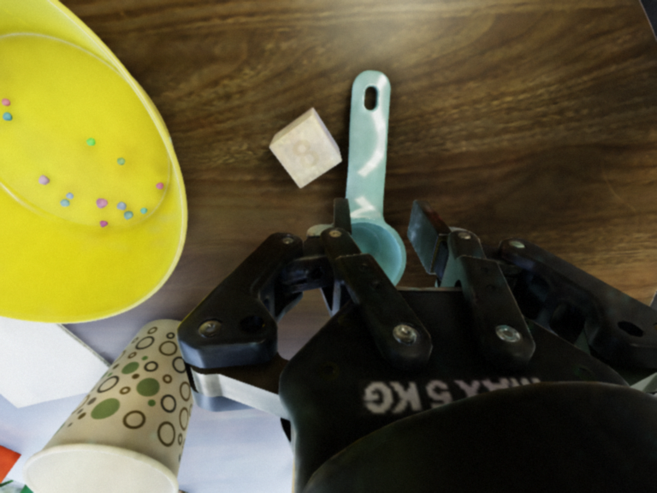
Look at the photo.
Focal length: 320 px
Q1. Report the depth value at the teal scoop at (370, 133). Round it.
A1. 19 centimeters.

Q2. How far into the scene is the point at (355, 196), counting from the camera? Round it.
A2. 20 centimeters.

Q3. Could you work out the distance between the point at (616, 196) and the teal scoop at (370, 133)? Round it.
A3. 19 centimeters.

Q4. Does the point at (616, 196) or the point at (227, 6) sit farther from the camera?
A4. The point at (616, 196).

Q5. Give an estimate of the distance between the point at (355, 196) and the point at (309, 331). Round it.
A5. 15 centimeters.

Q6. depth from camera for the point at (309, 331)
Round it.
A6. 29 centimeters.

